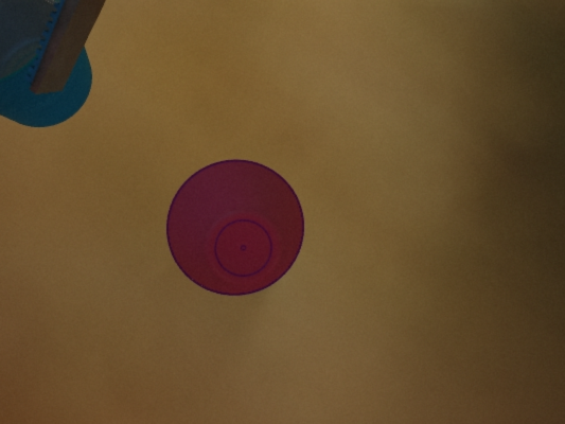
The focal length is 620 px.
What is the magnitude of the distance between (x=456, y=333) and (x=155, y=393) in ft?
0.65

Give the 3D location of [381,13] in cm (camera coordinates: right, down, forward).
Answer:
(7.1, -14.4, 45.3)

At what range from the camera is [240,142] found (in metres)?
0.43

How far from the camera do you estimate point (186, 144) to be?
0.43 m

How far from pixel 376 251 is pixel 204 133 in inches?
5.67

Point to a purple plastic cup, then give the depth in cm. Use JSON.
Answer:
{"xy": [239, 219], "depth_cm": 42.1}

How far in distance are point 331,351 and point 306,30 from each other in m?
0.23

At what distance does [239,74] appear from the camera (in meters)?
0.44

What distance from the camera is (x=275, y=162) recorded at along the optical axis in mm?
430

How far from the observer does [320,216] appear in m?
0.42

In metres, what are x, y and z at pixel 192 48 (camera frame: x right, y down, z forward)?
(-0.065, -0.118, 0.447)

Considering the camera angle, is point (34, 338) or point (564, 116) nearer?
point (34, 338)

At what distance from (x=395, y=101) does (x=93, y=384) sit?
279mm

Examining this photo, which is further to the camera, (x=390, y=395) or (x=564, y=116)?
(x=564, y=116)

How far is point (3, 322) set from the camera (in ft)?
1.34

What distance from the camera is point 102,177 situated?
42.7 cm

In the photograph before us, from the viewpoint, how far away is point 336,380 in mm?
402
